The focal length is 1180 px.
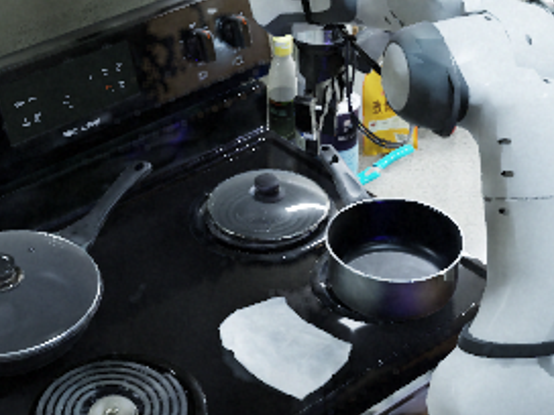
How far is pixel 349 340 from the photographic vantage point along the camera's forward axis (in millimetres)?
1630

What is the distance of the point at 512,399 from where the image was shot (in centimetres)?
109.1

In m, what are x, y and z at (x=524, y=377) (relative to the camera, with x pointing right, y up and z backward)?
(0.222, -0.152, -1.089)

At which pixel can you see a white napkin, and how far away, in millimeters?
(275, 346), 1621 millimeters

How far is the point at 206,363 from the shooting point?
5.234ft

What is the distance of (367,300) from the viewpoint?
162.2 cm

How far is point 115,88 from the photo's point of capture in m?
1.795

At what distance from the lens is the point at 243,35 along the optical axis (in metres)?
1.875

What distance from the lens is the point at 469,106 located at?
3.716ft

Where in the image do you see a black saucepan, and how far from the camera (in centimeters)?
(375, 263), 174.7 centimeters

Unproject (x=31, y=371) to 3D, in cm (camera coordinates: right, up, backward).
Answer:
(-32.9, -21.9, -158.2)

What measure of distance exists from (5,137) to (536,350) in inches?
35.59

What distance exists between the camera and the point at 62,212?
183.6 cm

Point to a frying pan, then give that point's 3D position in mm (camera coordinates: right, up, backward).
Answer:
(21, 367), at (-331, -207, -1529)
